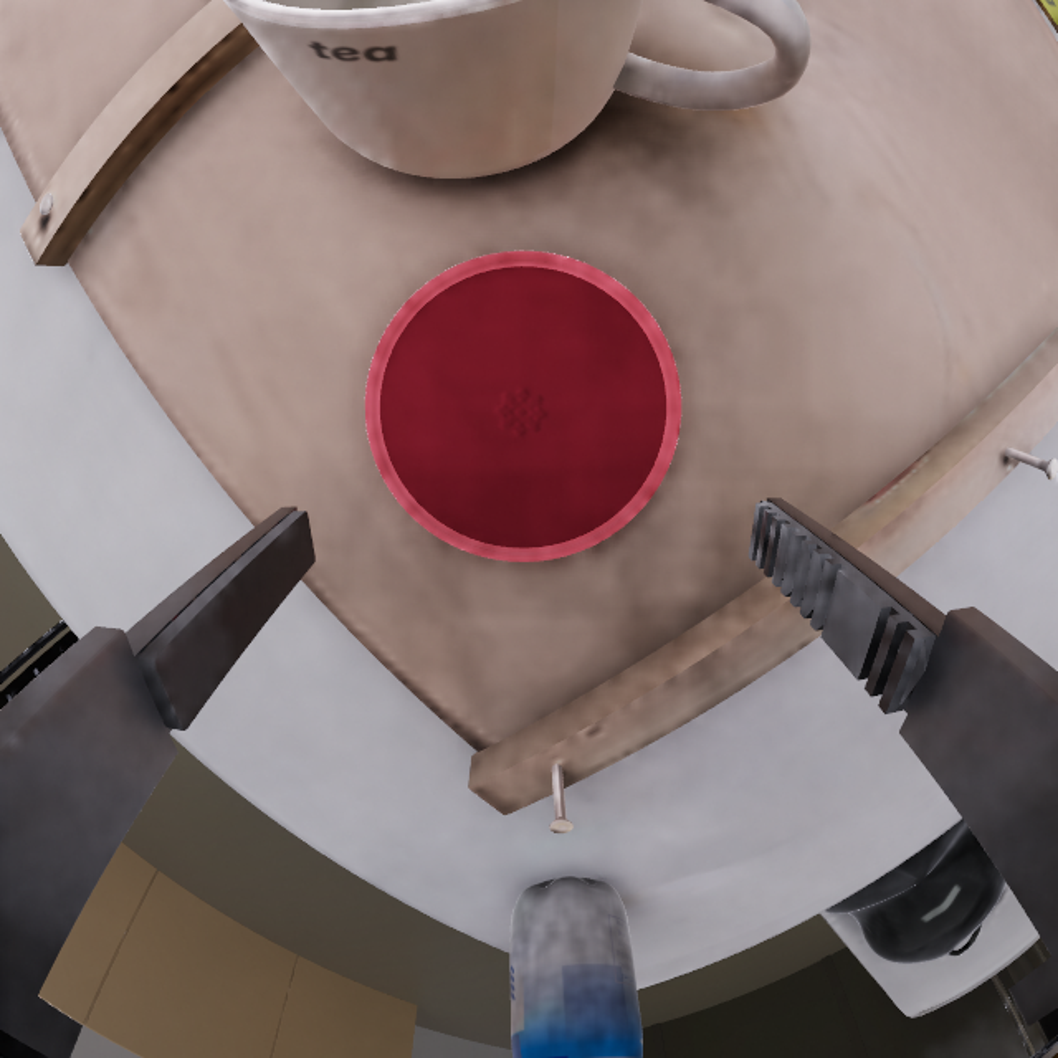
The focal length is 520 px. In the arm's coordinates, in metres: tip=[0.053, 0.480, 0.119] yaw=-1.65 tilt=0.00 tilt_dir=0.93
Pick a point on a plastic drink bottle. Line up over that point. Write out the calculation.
Plastic drink bottle: at (574, 954)
Going straight down, the gripper lands at: (530, 468)
Gap right in the image ~ 0.017 m
Gap up in the image ~ -0.217 m
Image right, in the arm's axes = (cos(yaw), sin(yaw)) = (cos(-1.65), sin(-1.65)) = (-0.079, -0.997)
Image up, in the arm's axes = (-sin(yaw), cos(yaw)) = (0.997, -0.079)
Move = gap right * image right + gap up * image up = 0.017 * (-0.079, -0.997) + (-0.217) * (0.997, -0.079) = (-0.218, 0.000) m
Goal = tip + move = (0.053, 0.480) + (-0.218, 0.000) = (-0.165, 0.480) m
Distance to move = sqrt((-0.218)**2 + 0.000**2) = 0.218 m
Lined up to begin with (within 0.02 m)? 0.218 >= 0.02, so no
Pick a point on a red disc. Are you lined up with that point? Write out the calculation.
Red disc: at (554, 392)
Going straight down, the gripper lands at: (530, 468)
Gap right in the image ~ 0.007 m
Gap up in the image ~ 0.022 m
Image right, in the arm's axes = (cos(yaw), sin(yaw)) = (cos(-1.65), sin(-1.65)) = (-0.079, -0.997)
Image up, in the arm's axes = (-sin(yaw), cos(yaw)) = (0.997, -0.079)
Move = gap right * image right + gap up * image up = 0.007 * (-0.079, -0.997) + 0.022 * (0.997, -0.079) = (0.021, -0.009) m
Goal = tip + move = (0.053, 0.480) + (0.021, -0.009) = (0.074, 0.471) m
Distance to move = sqrt(0.021**2 + (-0.009)**2) = 0.023 m
Lined up (within 0.02 m)? 0.023 >= 0.02, so no
